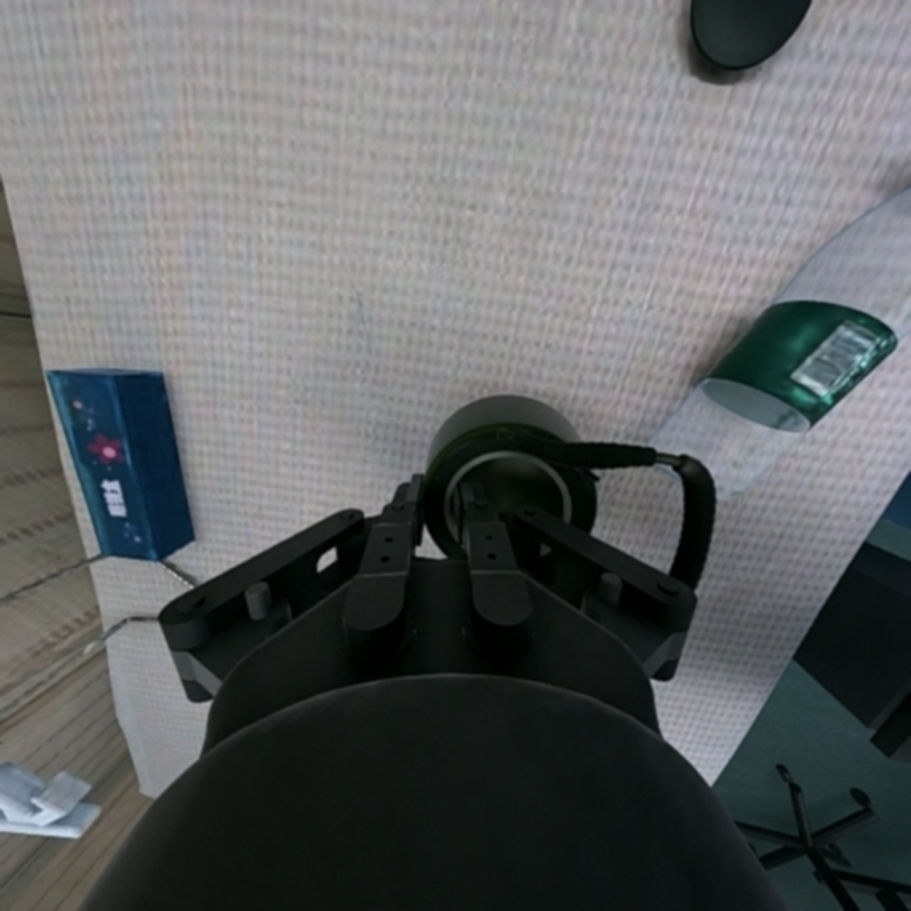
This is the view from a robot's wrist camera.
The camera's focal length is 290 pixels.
Please estimate the real-world length of the dark blue box, taking its longest visible dimension. Measure in mm. Tell me briefly. 168 mm end to end.
distance from camera to the dark blue box in mm? Tell me briefly. 246 mm from the camera.
